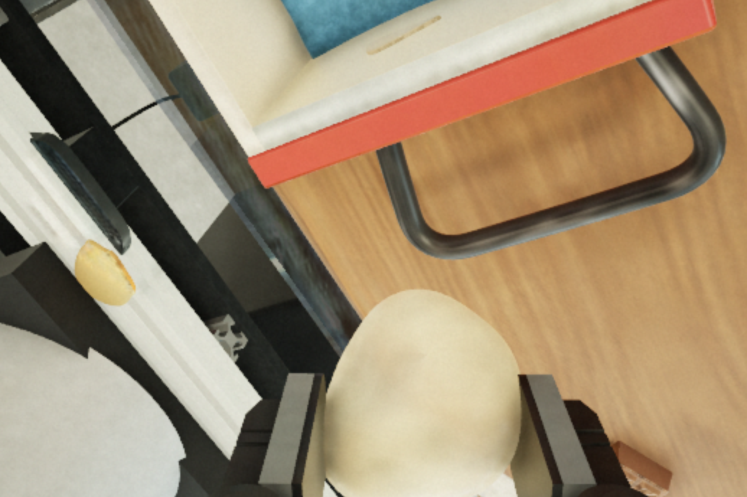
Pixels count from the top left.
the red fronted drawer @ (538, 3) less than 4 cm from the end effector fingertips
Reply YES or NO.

NO

